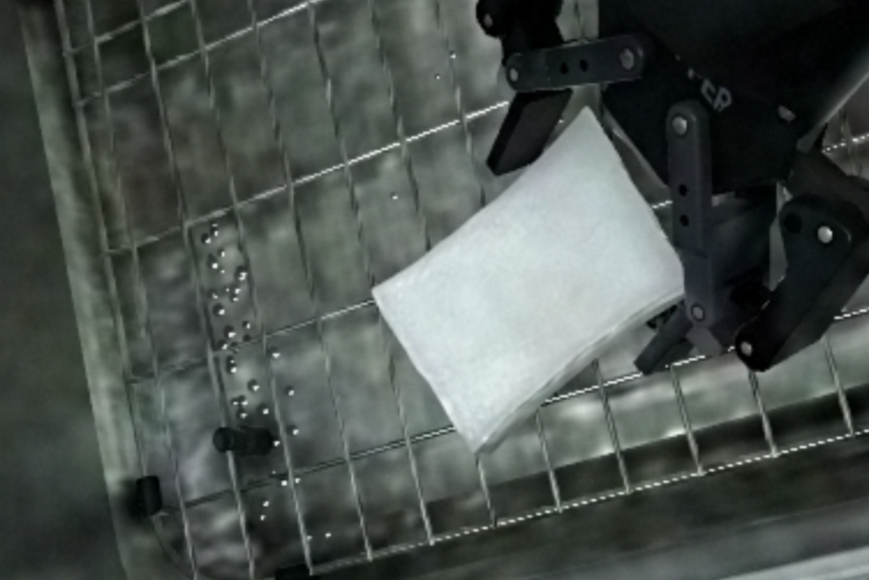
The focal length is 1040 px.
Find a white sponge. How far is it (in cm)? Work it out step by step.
Position in the image: (597, 236)
Edges: (422, 374), (642, 196)
Span in pixels = √((642 - 422)² + (374 - 196)²) = 283 px
Real span ≈ 10.3 cm
Depth = focal length · real span / span in pixels = 1040 · 10.3 / 283 = 37.9 cm
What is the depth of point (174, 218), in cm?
48.9
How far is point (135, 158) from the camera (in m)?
0.495
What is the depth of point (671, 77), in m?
0.288
